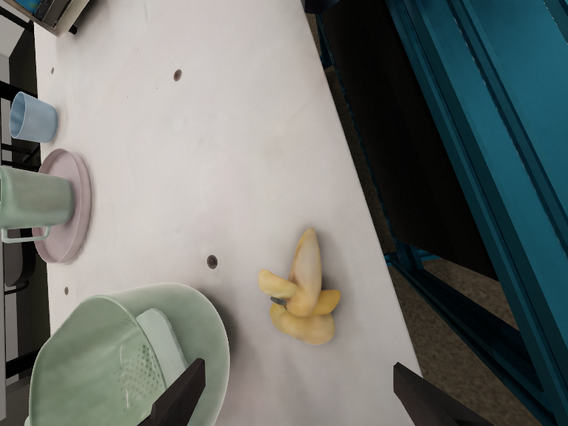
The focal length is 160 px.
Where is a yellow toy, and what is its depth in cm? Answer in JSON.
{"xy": [305, 316], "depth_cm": 14.3}
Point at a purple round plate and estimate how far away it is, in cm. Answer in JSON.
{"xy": [66, 160], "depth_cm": 39.6}
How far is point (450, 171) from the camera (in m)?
0.17
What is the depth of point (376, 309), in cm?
15.2
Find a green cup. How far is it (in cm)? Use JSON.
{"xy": [26, 207], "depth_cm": 31.1}
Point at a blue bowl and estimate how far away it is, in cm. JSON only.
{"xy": [33, 124], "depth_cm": 39.0}
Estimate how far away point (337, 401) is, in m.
0.16
